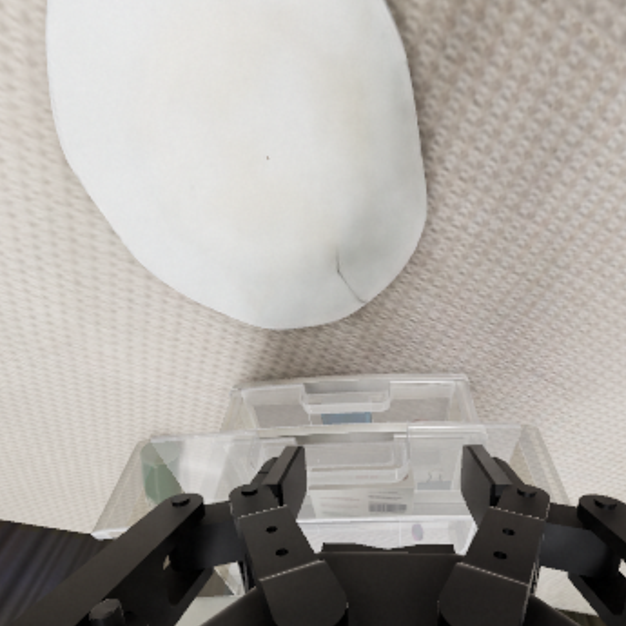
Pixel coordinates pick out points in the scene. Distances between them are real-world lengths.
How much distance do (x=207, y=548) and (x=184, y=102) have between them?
0.750ft

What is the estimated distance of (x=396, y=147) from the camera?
0.236 meters

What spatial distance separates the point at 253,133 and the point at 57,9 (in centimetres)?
9.0

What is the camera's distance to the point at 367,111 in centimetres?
23.7

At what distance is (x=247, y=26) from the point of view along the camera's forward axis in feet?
0.759

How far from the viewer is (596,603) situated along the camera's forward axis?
0.224 feet

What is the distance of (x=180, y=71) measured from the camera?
244 mm

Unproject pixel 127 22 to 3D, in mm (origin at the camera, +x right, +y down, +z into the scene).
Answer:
(-79, -120, 235)

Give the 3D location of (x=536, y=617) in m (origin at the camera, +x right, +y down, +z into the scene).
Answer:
(0.040, 0.054, 0.048)

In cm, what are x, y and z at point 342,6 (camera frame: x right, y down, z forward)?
(2.0, -12.5, 21.7)

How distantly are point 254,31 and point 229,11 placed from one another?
0.013 metres

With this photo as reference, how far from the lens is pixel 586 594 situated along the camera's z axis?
0.072 metres

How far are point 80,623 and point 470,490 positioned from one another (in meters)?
0.117

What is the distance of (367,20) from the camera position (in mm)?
215

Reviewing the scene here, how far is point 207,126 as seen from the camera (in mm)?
253

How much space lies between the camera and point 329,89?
0.778 feet
